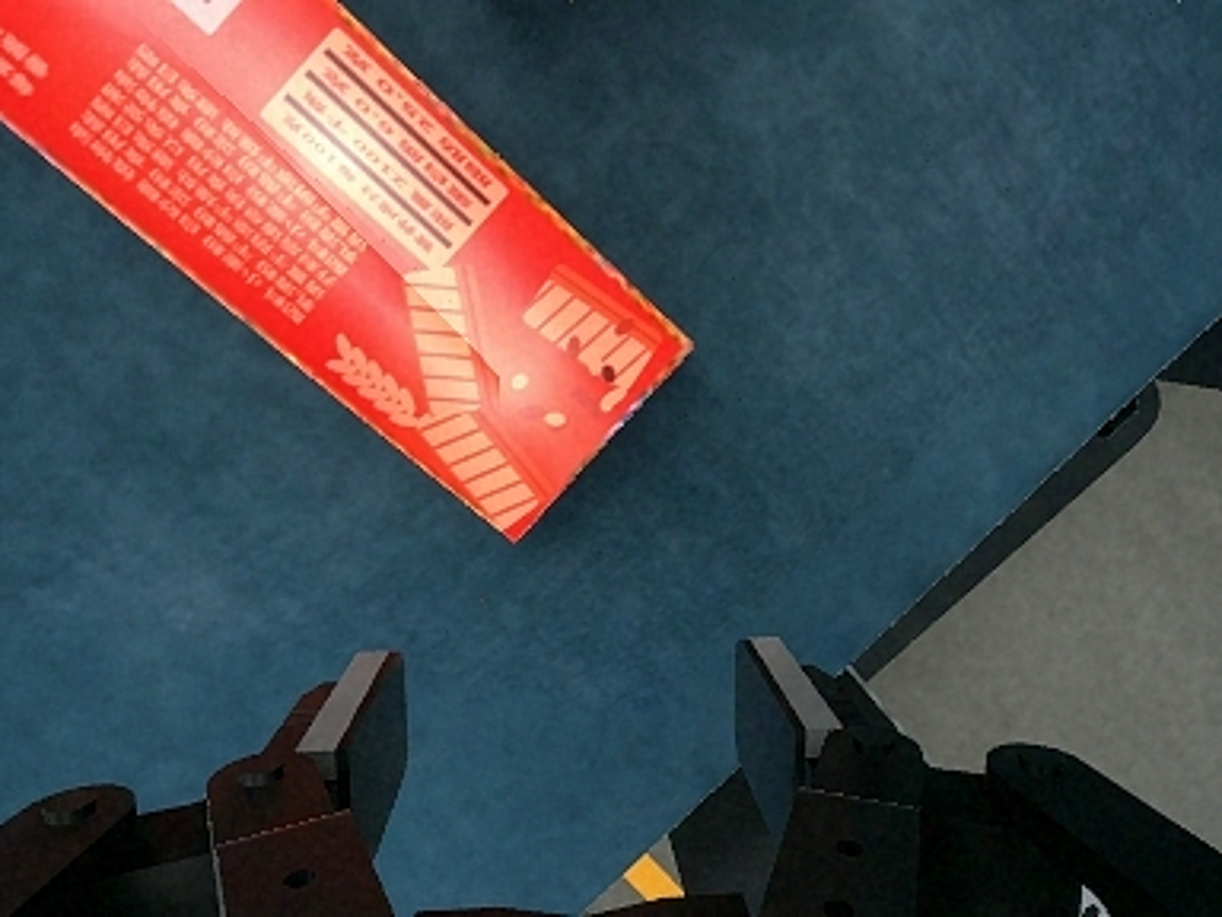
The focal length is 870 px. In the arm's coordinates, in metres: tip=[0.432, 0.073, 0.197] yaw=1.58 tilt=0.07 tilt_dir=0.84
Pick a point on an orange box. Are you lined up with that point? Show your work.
Orange box: at (507, 300)
Going straight down, the gripper lands at: (544, 505)
Error right in the image ≈ -0.009 m
Error up in the image ≈ 0.064 m
Image right, in the arm's axes = (cos(yaw), sin(yaw)) = (cos(1.58), sin(1.58)) = (-0.009, 1.000)
Image up, in the arm's axes = (-sin(yaw), cos(yaw)) = (-1.000, -0.009)
Move = error right * image right + error up * image up = -0.009 * (-0.009, 1.000) + 0.064 * (-1.000, -0.009) = (-0.064, -0.010) m
Target = tip + move = (0.432, 0.073) + (-0.064, -0.010) = (0.368, 0.063) m
Distance to move = sqrt((-0.064)^2 + (-0.010)^2) = 0.065 m
Lined up (within 0.02 m)? 0.065 >= 0.02, so no
